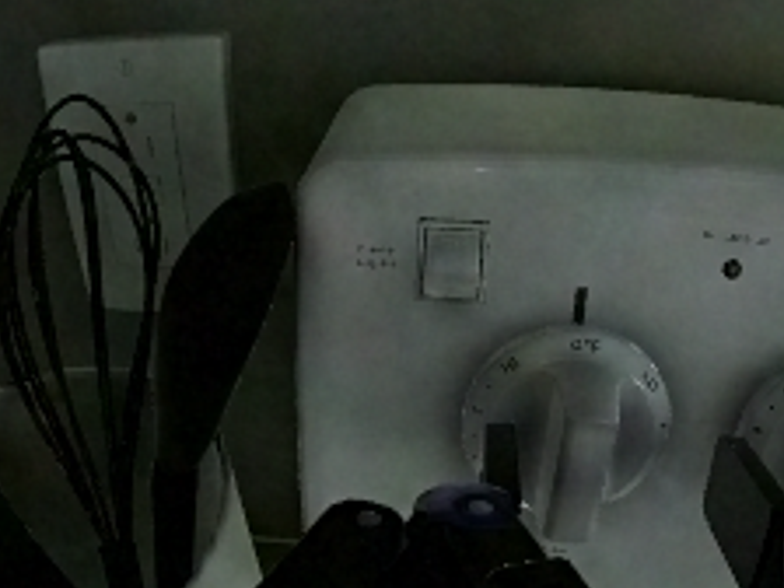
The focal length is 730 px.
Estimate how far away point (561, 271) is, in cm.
16.9
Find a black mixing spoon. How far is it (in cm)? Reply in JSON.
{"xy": [194, 404], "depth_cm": 17.5}
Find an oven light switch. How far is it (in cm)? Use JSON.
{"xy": [456, 257], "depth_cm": 16.5}
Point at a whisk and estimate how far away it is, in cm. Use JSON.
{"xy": [113, 565], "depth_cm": 22.4}
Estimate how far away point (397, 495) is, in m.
0.196
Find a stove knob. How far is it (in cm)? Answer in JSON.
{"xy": [607, 393], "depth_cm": 15.9}
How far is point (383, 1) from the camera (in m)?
0.213
